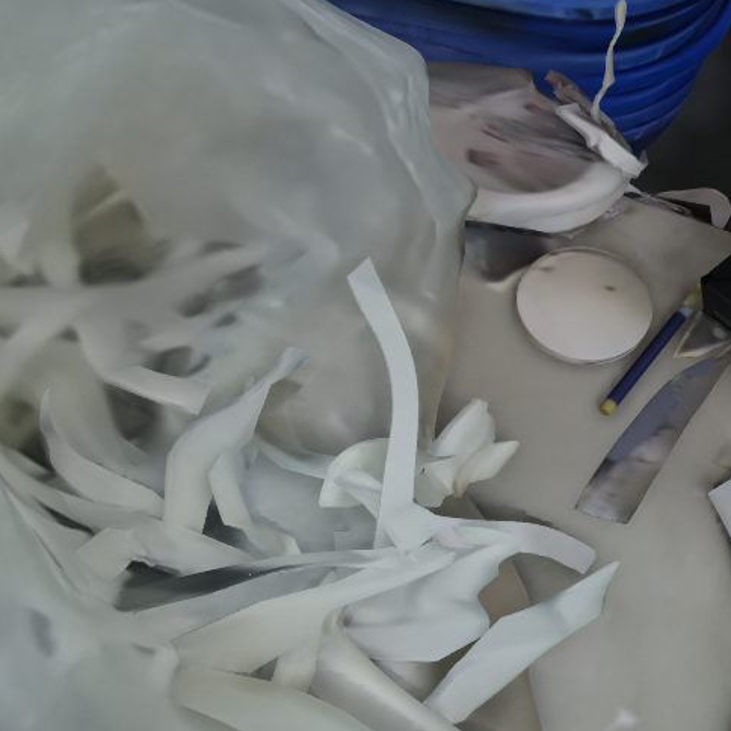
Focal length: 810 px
[request] The navy pen at pixel (627,381) — depth?
[reply] 46.8 cm.
[request] Which is further into the scene, the pale grey strip at pixel (651,426) or the spot at (207,482)?
[reply] The pale grey strip at pixel (651,426).
[request] Measure the pale grey strip at pixel (651,426) to the navy pen at pixel (627,381), straight line.
[reply] 2.9 cm.
[request] Guess how far the spot at (293,523) is from the lens.
[reply] 39.3 cm.
[request] Range to the spot at (40,364)?
[reply] 42.4 cm.
[request] Am I right that the spot at (437,74) is closer to the camera than the spot at (55,239), or not?
[reply] No.
